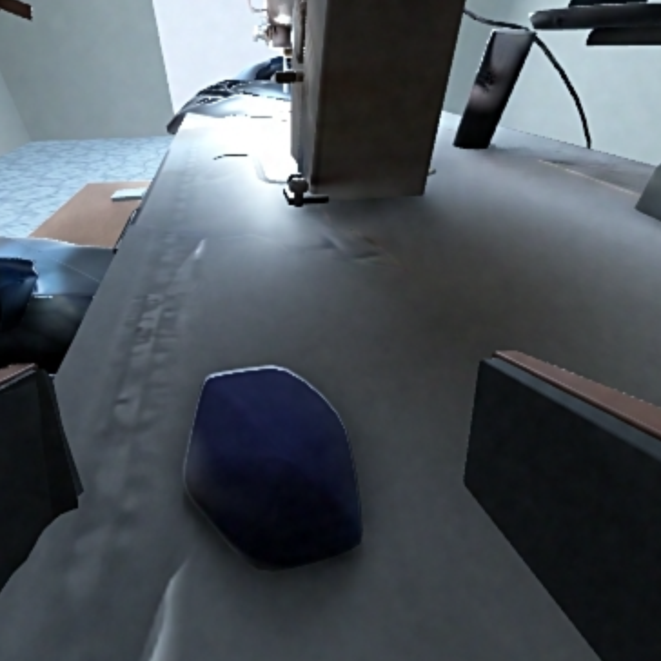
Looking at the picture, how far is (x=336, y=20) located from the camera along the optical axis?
0.206 m

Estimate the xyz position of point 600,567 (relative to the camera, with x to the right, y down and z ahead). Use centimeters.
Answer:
(2.8, 2.5, 4.1)

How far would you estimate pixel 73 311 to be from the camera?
0.811 feet

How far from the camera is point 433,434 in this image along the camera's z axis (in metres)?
0.116

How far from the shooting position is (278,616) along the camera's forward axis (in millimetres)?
74

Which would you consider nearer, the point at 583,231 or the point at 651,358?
the point at 651,358

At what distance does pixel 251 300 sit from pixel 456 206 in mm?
205

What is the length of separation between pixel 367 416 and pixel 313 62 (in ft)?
0.852

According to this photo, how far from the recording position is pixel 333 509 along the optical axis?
0.079 meters

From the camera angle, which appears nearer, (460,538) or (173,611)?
(173,611)

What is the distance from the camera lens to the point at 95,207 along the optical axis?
2.770ft

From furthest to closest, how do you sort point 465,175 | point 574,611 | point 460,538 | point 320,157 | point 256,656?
point 465,175 > point 320,157 > point 460,538 > point 256,656 > point 574,611

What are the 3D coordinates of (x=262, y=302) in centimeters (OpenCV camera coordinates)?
(-3.8, -1.5, 16.3)

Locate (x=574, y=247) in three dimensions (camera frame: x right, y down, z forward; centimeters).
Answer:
(15.0, -5.4, 23.7)

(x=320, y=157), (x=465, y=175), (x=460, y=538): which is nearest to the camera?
(x=460, y=538)

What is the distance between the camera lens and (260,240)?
216 mm

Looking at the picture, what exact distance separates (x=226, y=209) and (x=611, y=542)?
27.3cm

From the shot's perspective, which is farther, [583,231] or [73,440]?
[583,231]

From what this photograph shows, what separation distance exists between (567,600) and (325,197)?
0.892ft

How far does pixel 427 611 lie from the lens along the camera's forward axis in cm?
8.0

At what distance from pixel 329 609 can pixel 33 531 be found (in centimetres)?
6.4

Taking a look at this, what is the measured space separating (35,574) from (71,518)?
13 millimetres

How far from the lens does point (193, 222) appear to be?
0.758ft
